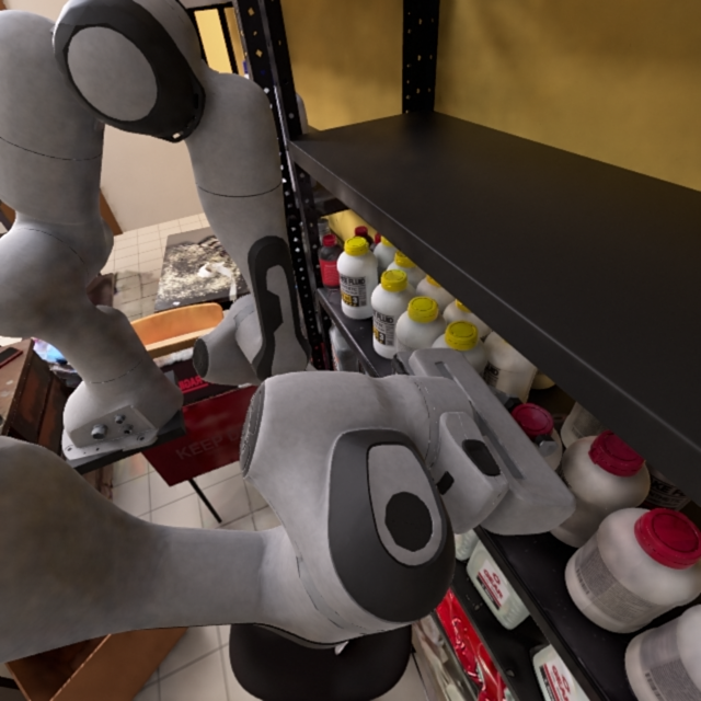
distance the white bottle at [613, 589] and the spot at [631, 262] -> Close to 289 mm.
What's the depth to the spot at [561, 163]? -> 490 mm from the camera.
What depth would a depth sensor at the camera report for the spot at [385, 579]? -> I'd estimate 204 mm.
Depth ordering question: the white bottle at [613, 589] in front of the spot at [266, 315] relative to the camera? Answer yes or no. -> Yes.
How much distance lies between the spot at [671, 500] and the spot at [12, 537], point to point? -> Roughly 546 mm.
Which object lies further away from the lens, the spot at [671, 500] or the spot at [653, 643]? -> The spot at [671, 500], it's more distant.
